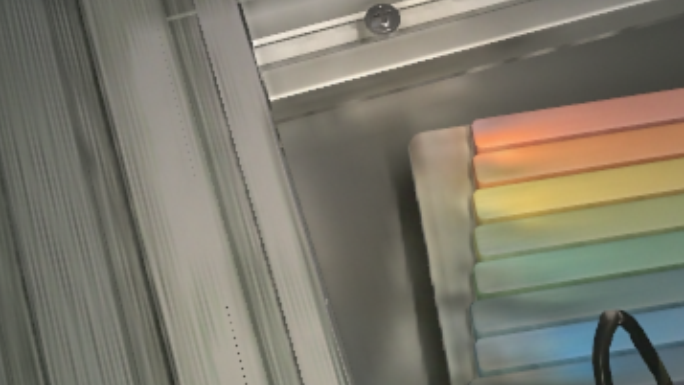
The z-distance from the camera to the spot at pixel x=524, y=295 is 47.2 cm.
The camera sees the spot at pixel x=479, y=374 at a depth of 46.5 cm.
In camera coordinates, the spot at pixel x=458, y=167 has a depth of 49.8 cm.
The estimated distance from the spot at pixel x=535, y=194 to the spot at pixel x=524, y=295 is 2.8 cm.
